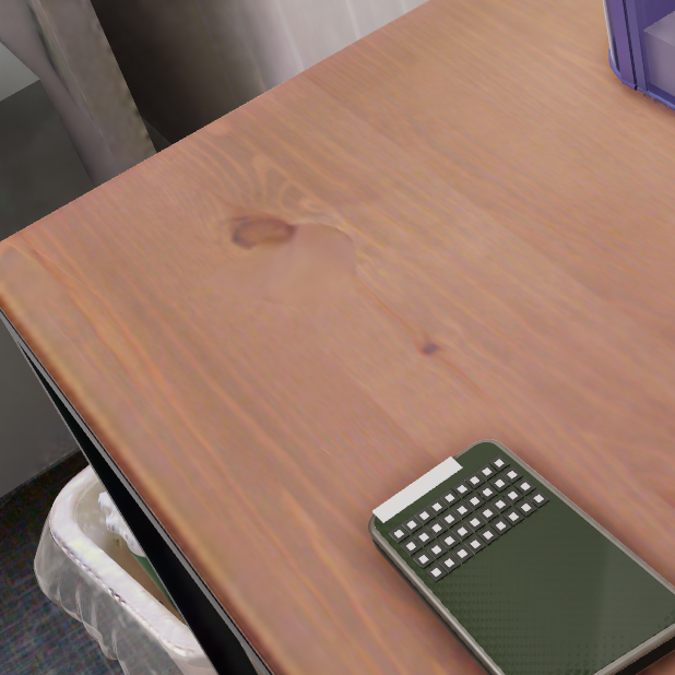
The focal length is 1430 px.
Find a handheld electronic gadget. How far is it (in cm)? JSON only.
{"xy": [481, 517], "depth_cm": 46.4}
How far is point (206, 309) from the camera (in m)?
0.585
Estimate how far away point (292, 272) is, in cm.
58.9
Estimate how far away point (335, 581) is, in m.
0.474
